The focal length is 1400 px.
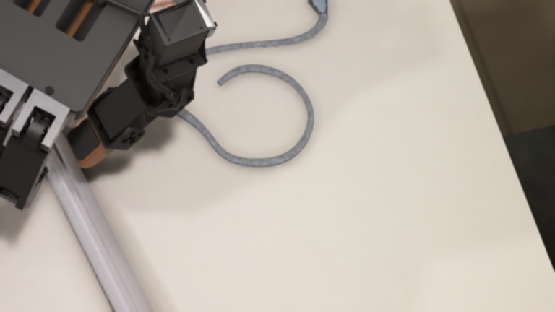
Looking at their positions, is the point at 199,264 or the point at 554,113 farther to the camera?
the point at 554,113

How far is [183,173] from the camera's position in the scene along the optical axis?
1045 mm

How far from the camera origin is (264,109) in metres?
1.074

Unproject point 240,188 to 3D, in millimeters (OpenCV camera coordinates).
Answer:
(-28, 24, 1041)

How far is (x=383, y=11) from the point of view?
3.675ft

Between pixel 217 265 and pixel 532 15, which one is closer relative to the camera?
pixel 217 265

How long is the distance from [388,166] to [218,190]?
12.9cm

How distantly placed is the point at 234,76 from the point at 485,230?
0.227 meters

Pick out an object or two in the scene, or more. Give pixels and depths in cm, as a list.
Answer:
- grey string (244, 68): 108.6 cm

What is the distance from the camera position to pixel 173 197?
1036mm

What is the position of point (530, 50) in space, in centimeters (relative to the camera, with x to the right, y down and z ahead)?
(41.7, -17.4, 229.9)

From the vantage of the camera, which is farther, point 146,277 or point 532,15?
point 532,15

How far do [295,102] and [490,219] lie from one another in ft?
0.570

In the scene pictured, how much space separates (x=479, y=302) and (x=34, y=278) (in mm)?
320

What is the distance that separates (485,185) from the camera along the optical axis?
1047mm

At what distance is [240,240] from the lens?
102.0 cm

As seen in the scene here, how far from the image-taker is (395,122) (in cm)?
107.1

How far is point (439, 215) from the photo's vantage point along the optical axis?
1.034 metres
